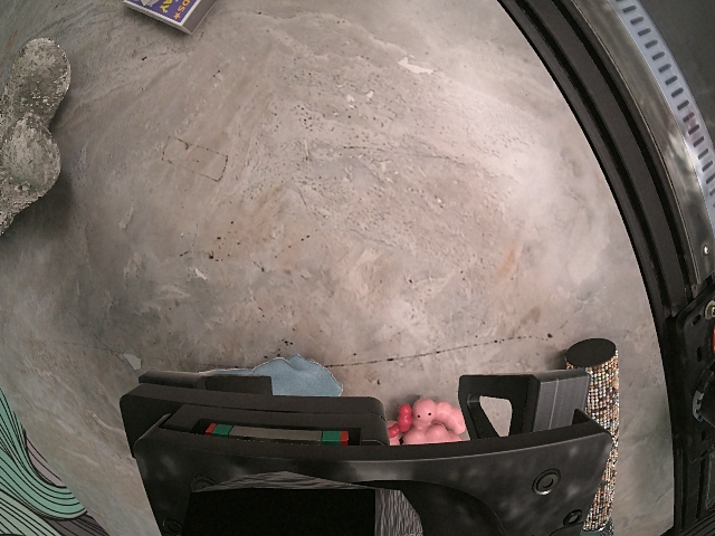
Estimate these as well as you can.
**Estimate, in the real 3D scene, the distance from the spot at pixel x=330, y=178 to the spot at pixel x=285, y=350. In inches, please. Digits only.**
4.8

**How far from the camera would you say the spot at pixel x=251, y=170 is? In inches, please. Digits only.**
8.8

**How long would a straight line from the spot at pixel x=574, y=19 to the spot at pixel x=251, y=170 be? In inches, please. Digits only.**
10.3

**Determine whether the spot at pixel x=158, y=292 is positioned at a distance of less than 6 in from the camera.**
No

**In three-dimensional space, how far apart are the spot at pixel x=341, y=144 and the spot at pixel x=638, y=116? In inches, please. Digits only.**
8.8

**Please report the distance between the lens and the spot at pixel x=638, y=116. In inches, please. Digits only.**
7.6

